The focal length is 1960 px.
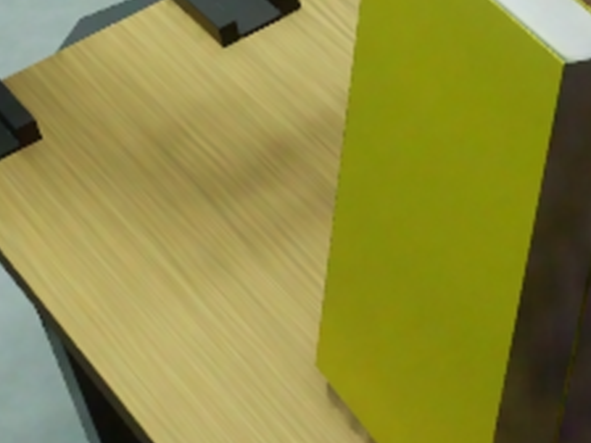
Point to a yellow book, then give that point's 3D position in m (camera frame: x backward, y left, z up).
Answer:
[447, 43], at (-0.843, -0.065, 0.077)

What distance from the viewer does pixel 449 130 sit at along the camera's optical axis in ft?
2.807

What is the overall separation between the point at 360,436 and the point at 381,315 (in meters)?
0.083

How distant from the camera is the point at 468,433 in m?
0.895

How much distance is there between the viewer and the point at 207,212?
1.148m

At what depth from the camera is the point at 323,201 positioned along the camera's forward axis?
1.136 m

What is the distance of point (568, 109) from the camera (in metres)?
0.785

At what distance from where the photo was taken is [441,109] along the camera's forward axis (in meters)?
0.858

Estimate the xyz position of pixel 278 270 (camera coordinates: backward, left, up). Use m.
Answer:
(-1.102, 0.009, -0.027)

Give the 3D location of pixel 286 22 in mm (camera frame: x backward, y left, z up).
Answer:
(-1267, 6, 128)

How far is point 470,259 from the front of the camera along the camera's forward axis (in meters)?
0.862

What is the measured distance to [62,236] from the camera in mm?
1157
